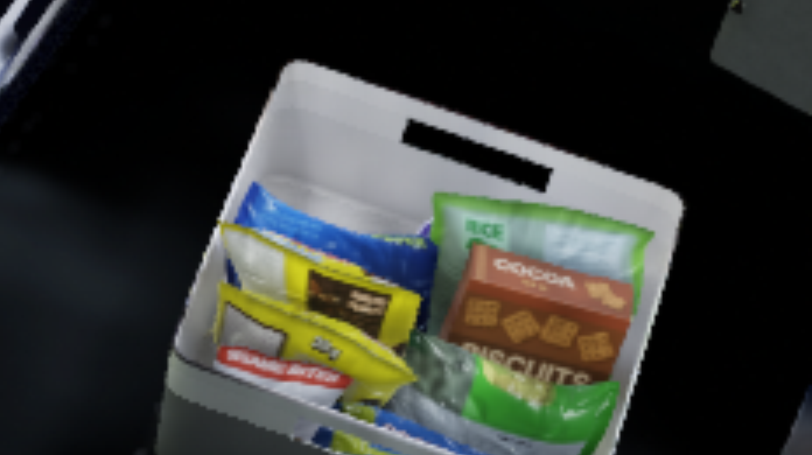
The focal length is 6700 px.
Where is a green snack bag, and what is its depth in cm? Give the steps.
Position in the image: (449, 404)
Opposite edges: (486, 454), (509, 367)
Span in pixels = √((509 - 486)² + (454 - 367)²) = 90 px
Physical span ≈ 5.1 cm
Distance from the camera = focal length × physical span / span in pixels = 6700 × 5.1 / 90 = 379.7 cm
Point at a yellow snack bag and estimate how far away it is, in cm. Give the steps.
Position in the image: (285, 334)
Opposite edges: (217, 309), (398, 386)
Span in pixels = √((398 - 217)² + (386 - 309)²) = 197 px
Physical span ≈ 11.4 cm
Distance from the camera = focal length × physical span / span in pixels = 6700 × 11.4 / 197 = 387.7 cm
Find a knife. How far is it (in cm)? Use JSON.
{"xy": [1, 54], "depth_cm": 411.9}
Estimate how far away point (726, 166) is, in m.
4.231
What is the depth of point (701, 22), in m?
4.237
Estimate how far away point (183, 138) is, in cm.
410.9
